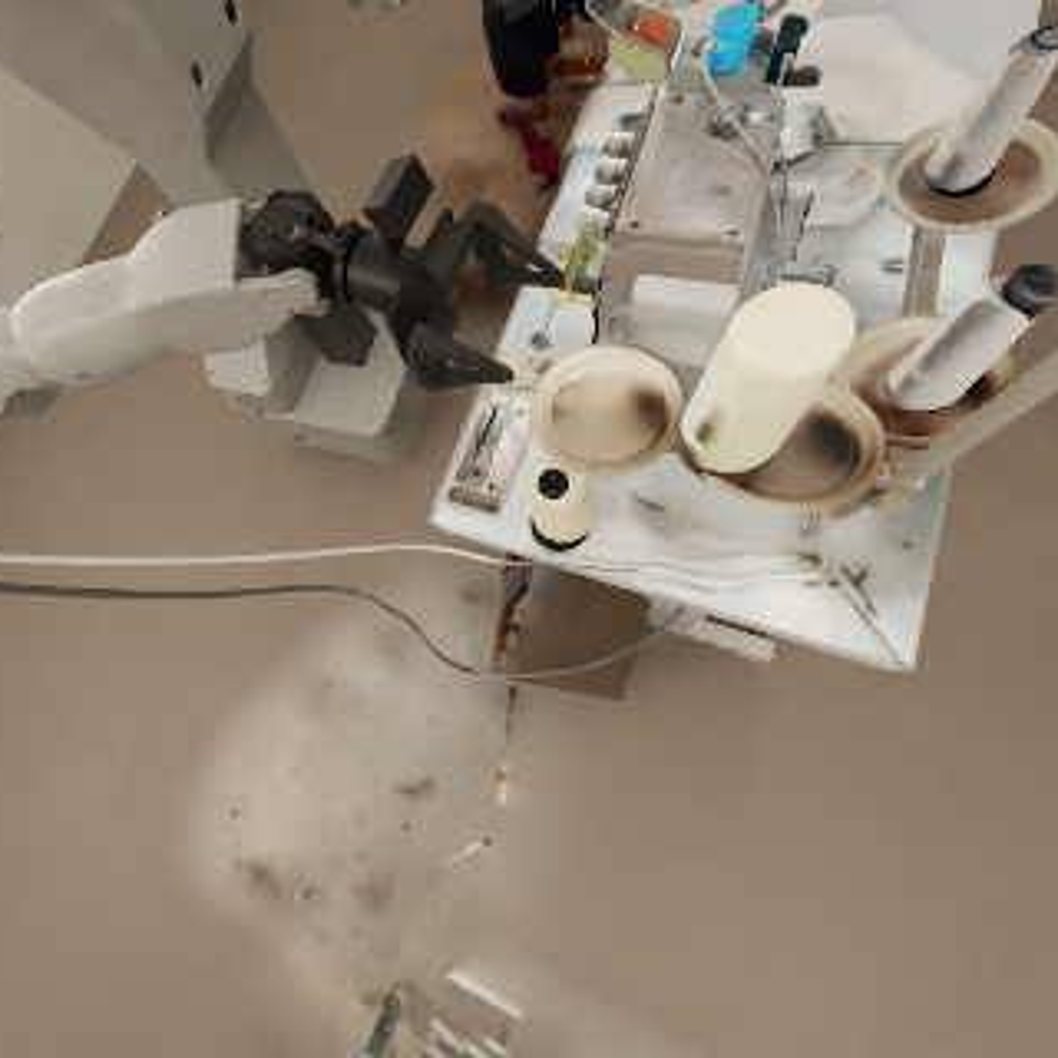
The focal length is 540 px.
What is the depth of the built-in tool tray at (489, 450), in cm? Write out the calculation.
Physical size ≈ 9.0 cm
Edge pixels: (460, 439), (522, 462)
Size in pixels = sqrt((522 - 460)^2 + (462 - 439)^2) = 66 px
Distance = focal length * physical size / size in pixels = 540 * 9.0 / 66 = 73.6 cm
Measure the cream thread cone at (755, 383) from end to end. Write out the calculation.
Physical size ≈ 15.2 cm
Edge pixels: (693, 472), (822, 288)
Size in pixels = sqrt((822 - 693)^2 + (472 - 288)^2) = 225 px
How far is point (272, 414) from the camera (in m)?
1.479
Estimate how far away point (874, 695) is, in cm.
115.6
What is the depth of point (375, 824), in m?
1.333
